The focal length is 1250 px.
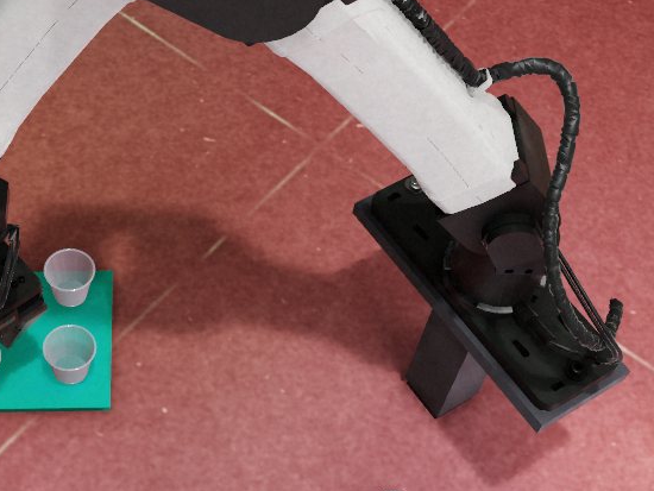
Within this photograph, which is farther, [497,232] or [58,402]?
[58,402]

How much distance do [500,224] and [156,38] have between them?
1.787 ft

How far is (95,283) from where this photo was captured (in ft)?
3.36

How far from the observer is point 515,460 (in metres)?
0.99

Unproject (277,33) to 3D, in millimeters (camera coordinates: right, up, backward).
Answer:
(-24, 102, -607)

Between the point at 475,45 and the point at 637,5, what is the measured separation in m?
0.19

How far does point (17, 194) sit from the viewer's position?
107.1cm

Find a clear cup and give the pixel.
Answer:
(73, 351)

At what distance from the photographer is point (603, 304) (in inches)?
43.05

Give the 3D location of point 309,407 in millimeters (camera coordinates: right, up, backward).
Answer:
(-14, -129, -994)

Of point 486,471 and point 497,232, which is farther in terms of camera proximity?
point 486,471

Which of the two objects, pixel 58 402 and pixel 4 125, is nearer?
pixel 4 125

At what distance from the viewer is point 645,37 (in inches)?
50.83

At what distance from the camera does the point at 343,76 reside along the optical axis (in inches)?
26.19

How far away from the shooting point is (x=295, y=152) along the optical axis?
44.96 inches

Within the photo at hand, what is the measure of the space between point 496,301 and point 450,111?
0.646ft

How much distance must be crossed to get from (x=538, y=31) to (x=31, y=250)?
559 mm

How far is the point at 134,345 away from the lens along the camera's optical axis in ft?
3.29
